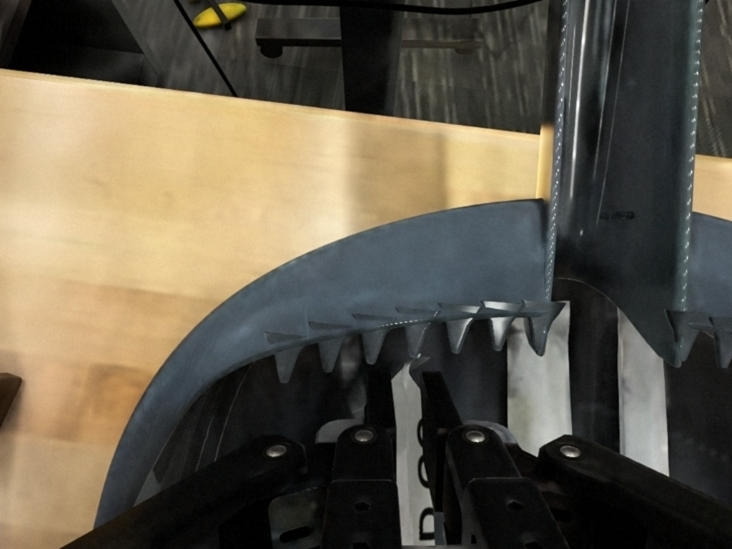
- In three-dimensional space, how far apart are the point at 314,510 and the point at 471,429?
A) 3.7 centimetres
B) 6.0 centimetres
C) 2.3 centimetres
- A)
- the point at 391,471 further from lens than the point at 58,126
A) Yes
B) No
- B)
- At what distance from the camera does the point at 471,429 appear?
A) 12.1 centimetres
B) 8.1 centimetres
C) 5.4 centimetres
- A)
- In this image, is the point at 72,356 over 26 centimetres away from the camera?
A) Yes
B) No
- B)
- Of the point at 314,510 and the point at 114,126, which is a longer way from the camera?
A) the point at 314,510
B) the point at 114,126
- B)
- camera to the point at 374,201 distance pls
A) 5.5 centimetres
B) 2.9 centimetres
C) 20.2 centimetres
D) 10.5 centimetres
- C)
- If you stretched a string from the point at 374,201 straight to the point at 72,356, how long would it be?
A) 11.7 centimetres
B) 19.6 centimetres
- A)
